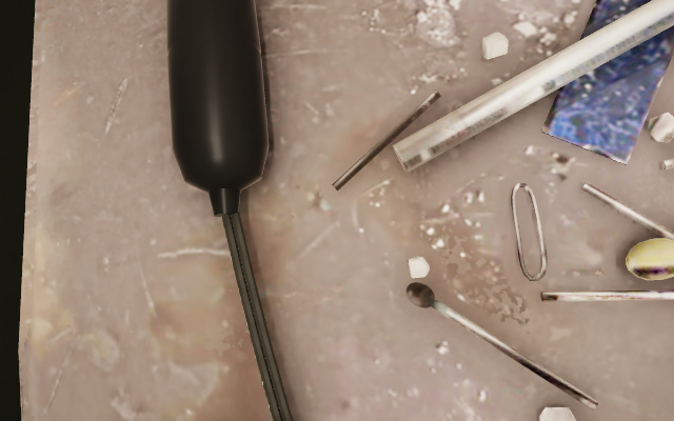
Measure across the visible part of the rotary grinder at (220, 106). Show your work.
Real size ≈ 2.3 cm
Endpoints: (170, 109), (265, 104)
Size in pixels = √((265 − 170)² + (109 − 104)²) = 95 px
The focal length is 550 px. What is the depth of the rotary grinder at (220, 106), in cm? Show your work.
Depth = focal length × real size ÷ size in pixels = 550 × 2.3 ÷ 95 = 13.3 cm
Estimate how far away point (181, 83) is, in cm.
13.1
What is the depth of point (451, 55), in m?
0.148
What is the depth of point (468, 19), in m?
0.149
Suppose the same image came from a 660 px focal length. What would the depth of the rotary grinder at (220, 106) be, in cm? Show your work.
Depth = focal length × real size ÷ size in pixels = 660 × 2.3 ÷ 95 = 16.0 cm
